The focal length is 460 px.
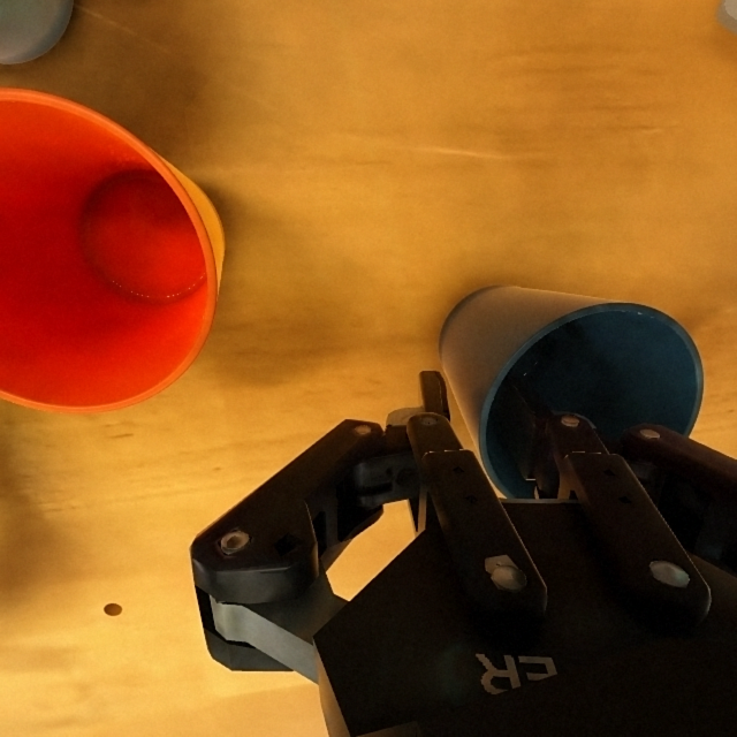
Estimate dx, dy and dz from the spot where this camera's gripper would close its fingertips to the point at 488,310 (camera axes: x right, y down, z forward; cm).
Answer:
(0.9, -3.3, 0.7)

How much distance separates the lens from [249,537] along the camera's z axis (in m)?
0.084

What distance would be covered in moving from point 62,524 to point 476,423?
217mm

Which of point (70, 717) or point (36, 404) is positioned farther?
point (70, 717)

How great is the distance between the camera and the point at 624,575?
2.86 inches

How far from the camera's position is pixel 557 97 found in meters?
0.191

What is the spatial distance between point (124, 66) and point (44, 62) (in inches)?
1.07

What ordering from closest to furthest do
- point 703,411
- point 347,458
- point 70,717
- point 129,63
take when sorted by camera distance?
point 347,458 < point 129,63 < point 703,411 < point 70,717

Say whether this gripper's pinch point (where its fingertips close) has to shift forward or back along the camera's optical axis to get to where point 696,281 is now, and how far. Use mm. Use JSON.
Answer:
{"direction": "forward", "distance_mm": 59}

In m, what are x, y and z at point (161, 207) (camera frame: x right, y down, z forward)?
(-0.082, -0.064, 0.182)

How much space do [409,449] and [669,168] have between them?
18.9 cm

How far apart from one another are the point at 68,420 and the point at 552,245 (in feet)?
0.786

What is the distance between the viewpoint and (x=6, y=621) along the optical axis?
25.0 centimetres

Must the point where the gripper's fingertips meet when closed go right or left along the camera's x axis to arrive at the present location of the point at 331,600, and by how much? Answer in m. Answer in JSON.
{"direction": "left", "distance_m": 0.044}

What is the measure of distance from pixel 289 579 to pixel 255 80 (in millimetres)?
177

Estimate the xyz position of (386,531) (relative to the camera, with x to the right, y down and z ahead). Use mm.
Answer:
(10, 93, 262)

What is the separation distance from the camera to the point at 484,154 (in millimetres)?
195

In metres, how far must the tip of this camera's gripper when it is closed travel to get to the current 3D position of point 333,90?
0.130

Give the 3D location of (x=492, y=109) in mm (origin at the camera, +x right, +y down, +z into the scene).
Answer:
(51, -107, 189)

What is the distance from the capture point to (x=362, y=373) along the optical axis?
0.224m

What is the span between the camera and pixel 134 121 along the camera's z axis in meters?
0.174

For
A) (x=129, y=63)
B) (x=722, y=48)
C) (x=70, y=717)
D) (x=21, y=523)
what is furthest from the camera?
(x=70, y=717)

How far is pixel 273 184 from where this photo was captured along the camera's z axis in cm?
18.8

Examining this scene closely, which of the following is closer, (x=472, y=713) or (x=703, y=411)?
(x=472, y=713)

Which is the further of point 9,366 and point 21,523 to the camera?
point 21,523

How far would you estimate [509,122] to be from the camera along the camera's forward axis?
19.2 centimetres

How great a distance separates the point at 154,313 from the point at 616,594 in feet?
0.581
